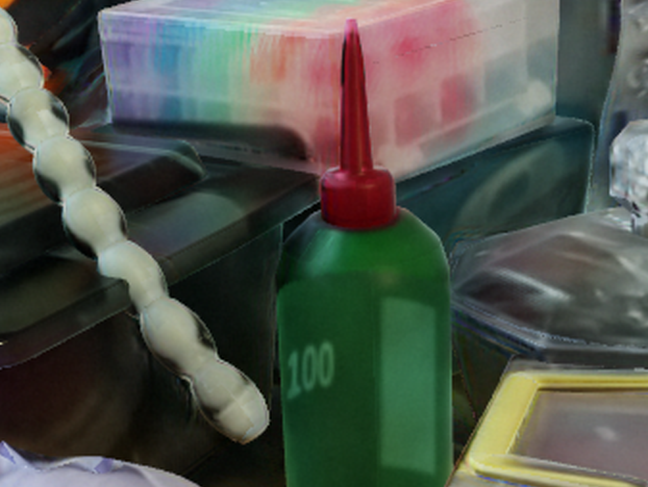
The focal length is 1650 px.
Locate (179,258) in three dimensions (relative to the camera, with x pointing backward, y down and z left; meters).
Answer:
(-0.413, 0.004, 0.036)

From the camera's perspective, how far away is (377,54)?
477 mm

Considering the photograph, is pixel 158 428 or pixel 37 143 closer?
pixel 37 143

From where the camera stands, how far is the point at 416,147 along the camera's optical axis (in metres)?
0.498

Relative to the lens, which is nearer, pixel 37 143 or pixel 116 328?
pixel 37 143

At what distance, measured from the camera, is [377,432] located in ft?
1.442

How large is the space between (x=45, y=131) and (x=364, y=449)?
122mm

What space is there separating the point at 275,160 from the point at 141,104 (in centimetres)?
5.4

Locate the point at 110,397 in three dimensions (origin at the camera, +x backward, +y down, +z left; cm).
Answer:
(-43.6, 4.1, 5.7)

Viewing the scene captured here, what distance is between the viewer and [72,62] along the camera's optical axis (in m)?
0.614

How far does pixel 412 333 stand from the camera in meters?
0.435

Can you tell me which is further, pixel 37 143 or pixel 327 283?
pixel 327 283

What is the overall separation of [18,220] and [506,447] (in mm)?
134

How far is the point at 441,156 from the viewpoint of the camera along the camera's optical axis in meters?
0.509

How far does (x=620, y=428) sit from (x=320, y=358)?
0.081 m

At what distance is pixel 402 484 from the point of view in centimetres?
44.6

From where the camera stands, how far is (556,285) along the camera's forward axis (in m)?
0.456
